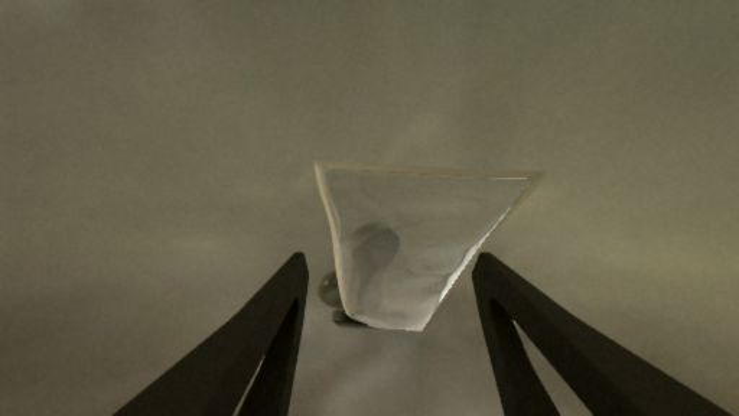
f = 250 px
Q: how far to the spot at <178, 272> from the fingertips
A: ~91mm.
Q: Tell me the along-axis distance from the gripper's tips to the spot at <150, 351>.
A: ~6mm.
Q: Should you shift left or right to be lined up with the spot at <150, 351>?
A: Left.
Q: Along the tool's pointing axis, how far past the tip is the spot at <520, 256>?
A: ~9mm.
Q: Measure the sideways offset of the spot at <520, 256> from the jaws.
A: 55mm right.
